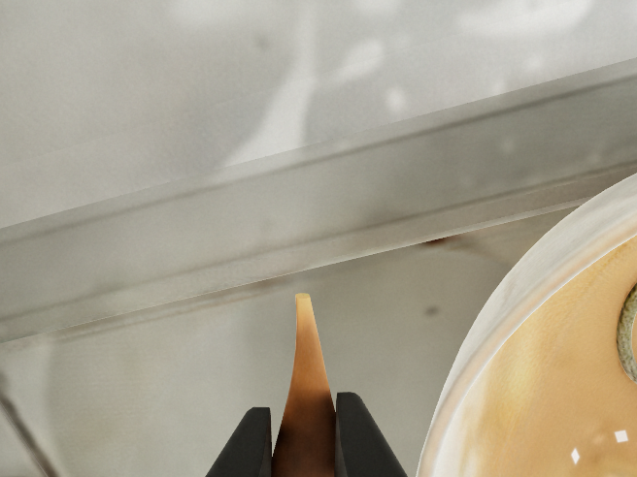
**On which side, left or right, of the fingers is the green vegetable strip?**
right

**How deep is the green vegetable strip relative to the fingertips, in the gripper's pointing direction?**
approximately 9.4 cm

